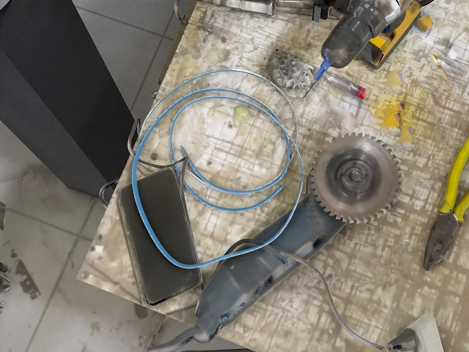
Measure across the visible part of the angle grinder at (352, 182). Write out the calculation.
True size ≈ 15.5 cm
Endpoints: (316, 253), (375, 141)
Size in pixels = √((375 - 316)² + (253 - 141)²) = 127 px
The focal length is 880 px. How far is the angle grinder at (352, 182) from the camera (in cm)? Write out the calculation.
Depth = focal length · true size / size in pixels = 880 · 15.5 / 127 = 107.4 cm
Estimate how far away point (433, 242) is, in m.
1.119
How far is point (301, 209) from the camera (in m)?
1.070
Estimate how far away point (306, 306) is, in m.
1.105
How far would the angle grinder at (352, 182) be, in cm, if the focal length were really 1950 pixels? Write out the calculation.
Depth = focal length · true size / size in pixels = 1950 · 15.5 / 127 = 238.0 cm
